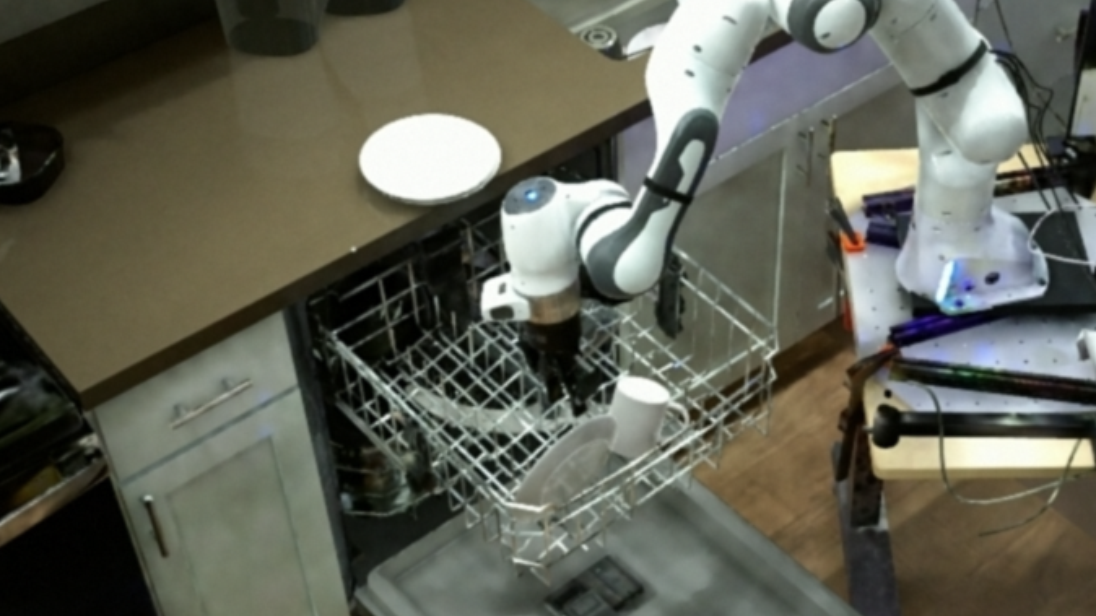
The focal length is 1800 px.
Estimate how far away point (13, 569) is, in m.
2.409
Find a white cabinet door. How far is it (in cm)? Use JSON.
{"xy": [270, 553], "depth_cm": 282.8}
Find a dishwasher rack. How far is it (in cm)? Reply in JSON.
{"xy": [446, 280], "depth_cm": 284.7}
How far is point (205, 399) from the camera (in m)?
2.534
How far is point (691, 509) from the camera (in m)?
3.138
